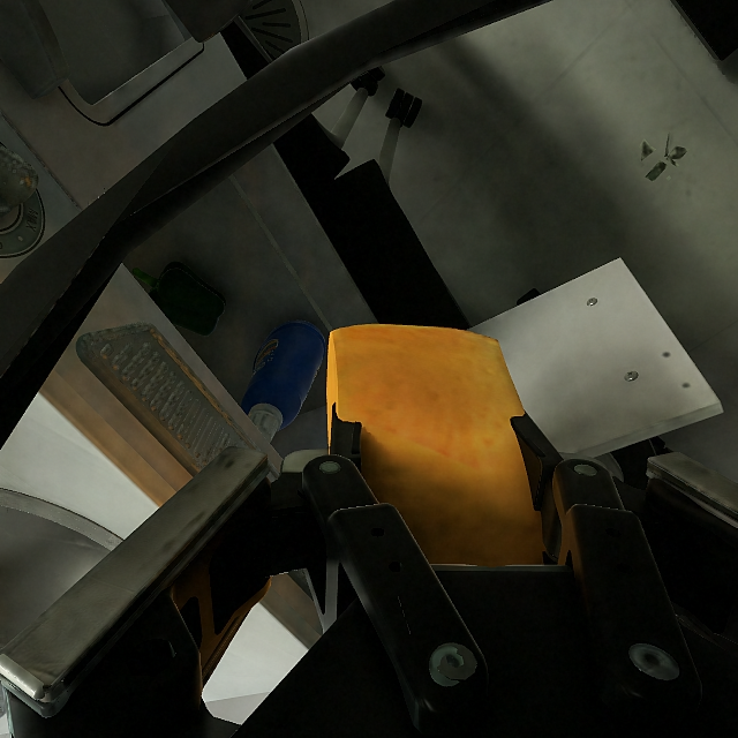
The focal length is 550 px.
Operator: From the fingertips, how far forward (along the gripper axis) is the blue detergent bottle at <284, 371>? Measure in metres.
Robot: 0.24 m
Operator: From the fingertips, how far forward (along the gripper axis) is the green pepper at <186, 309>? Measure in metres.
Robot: 0.28 m
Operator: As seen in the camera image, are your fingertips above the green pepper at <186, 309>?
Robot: no
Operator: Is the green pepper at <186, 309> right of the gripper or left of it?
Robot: left
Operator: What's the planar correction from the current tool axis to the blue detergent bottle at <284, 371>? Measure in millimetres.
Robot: left 69 mm and down 69 mm
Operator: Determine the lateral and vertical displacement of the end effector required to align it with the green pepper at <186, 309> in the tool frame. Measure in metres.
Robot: left 0.15 m and down 0.03 m
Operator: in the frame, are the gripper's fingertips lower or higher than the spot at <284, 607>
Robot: higher
